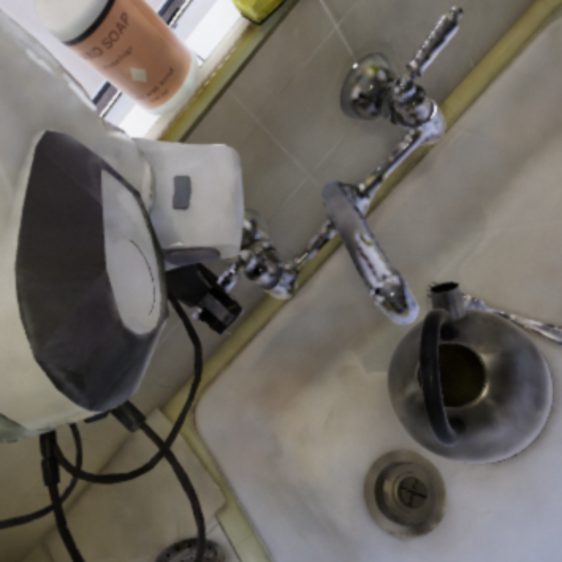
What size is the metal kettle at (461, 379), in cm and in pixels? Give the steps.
Physical span: about 19.2 cm
Endpoints: (402, 337), (539, 436)
Span in the image = sqrt((539 - 402)^2 + (436 - 337)^2) = 169 px
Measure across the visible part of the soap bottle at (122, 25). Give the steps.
Physical span: about 6.7 cm
Endpoints: (85, 63), (147, 1)
Span in the image = sqrt((147 - 85)^2 + (63 - 1)^2) = 88 px
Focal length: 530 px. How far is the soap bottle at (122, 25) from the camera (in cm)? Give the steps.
Depth = focal length * physical span / span in the image = 530 * 6.7 / 88 = 40.4 cm
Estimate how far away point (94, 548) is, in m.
0.73
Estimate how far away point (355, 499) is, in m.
0.75
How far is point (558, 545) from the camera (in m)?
0.61
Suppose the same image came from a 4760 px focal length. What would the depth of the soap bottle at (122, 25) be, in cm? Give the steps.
Depth = focal length * physical span / span in the image = 4760 * 6.7 / 88 = 362.4 cm
